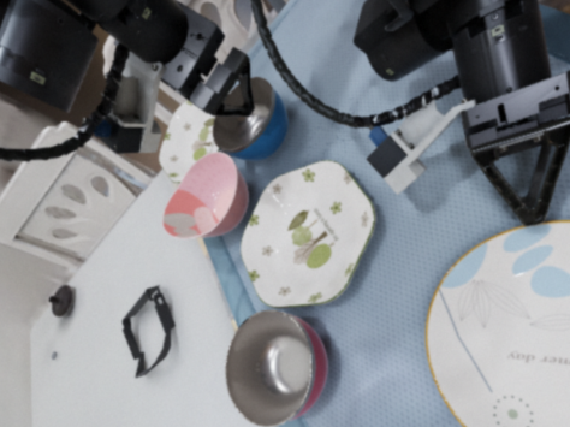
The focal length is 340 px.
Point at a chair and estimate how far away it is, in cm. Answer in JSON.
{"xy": [30, 193], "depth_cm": 76.9}
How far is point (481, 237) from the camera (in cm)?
33.4
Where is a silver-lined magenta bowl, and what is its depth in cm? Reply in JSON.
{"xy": [261, 375], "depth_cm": 41.5}
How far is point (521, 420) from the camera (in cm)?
27.5
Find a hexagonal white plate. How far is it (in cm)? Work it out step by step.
Pixel: (314, 255)
Edges: (272, 307), (340, 163)
Apparent span = √((340 - 272)² + (307 - 163)²) = 159 px
Physical span ≈ 19.6 cm
Depth = focal length · physical span / apparent span = 340 · 19.6 / 159 = 41.9 cm
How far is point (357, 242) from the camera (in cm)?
39.0
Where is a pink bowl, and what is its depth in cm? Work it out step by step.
Pixel: (206, 182)
Edges: (186, 239), (234, 163)
Apparent span = √((234 - 186)² + (239 - 163)²) = 90 px
Physical span ≈ 13.4 cm
Depth = focal length · physical span / apparent span = 340 · 13.4 / 90 = 50.6 cm
